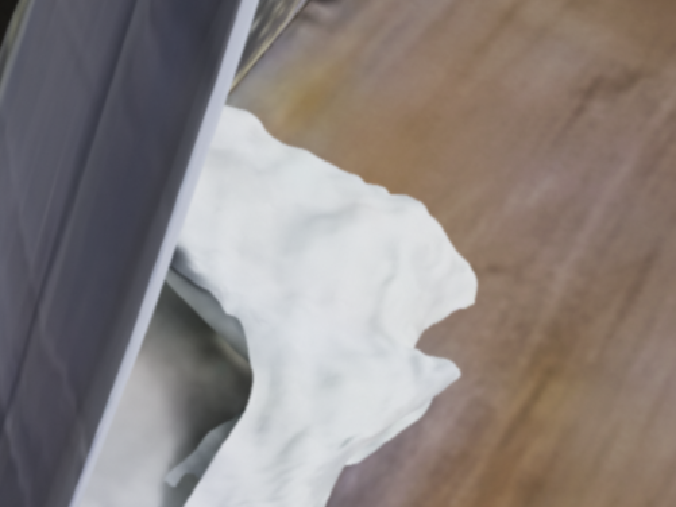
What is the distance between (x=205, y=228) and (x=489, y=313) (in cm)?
13.8

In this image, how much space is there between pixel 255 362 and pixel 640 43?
0.273 meters

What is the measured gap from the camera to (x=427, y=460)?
2.422 ft

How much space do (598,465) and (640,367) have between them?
41 mm

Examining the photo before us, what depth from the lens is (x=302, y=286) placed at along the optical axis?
0.666 metres

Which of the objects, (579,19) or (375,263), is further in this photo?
(579,19)

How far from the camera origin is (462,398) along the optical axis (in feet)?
2.483

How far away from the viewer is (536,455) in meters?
0.752

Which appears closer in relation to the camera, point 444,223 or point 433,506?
point 433,506

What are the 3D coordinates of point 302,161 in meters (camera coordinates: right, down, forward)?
(-0.008, -0.022, 0.688)

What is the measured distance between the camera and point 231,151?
26.77 inches

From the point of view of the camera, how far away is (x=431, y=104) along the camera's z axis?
0.831 metres

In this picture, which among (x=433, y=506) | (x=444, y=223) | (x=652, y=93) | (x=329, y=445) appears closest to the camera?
(x=329, y=445)

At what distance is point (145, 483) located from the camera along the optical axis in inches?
25.26

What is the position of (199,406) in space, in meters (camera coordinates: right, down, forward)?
(-0.031, 0.034, 0.662)

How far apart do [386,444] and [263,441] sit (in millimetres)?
107

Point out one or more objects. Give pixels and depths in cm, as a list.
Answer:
- white tissue (331, 244): 67.4 cm

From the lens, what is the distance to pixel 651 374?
30.92 inches
